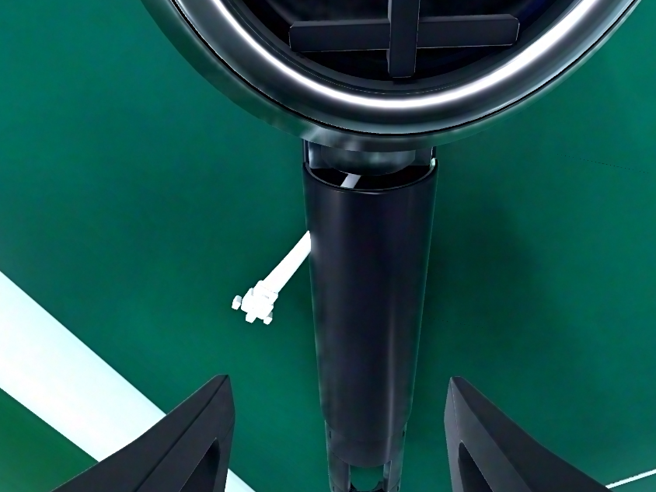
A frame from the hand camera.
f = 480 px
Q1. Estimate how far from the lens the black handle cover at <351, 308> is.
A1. 135 mm

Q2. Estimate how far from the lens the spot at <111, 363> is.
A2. 207 mm

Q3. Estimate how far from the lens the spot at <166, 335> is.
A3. 199 mm

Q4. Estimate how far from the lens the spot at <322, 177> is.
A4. 143 mm

